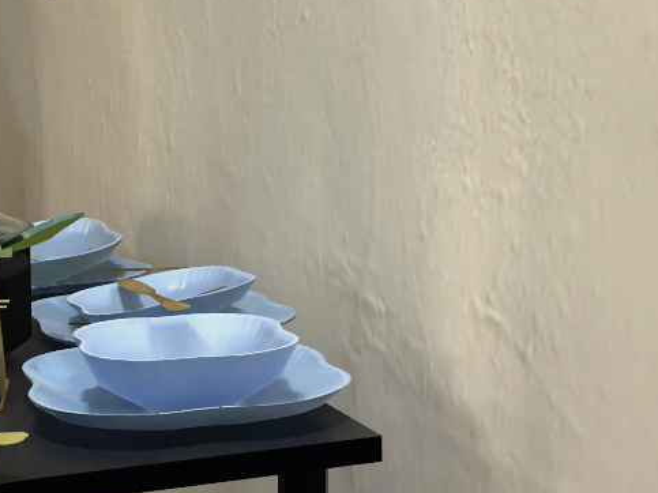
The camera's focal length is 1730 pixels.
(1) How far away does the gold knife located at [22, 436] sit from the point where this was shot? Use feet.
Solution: approx. 3.9 feet
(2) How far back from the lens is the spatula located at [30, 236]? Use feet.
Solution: approx. 4.9 feet
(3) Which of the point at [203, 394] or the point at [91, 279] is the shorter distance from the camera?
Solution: the point at [203, 394]
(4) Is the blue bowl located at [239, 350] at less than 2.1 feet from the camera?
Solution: no
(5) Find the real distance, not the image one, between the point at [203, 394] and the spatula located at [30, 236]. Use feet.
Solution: approx. 0.9 feet
